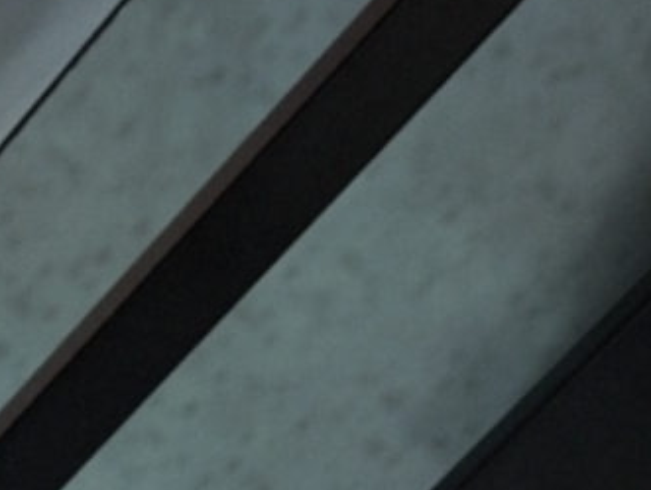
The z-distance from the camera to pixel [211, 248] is 0.14 metres.
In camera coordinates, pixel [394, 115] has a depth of 0.14 metres.
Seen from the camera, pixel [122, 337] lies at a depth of 0.14 metres.
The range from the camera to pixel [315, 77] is 0.14 metres.
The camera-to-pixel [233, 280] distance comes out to 0.14 metres.
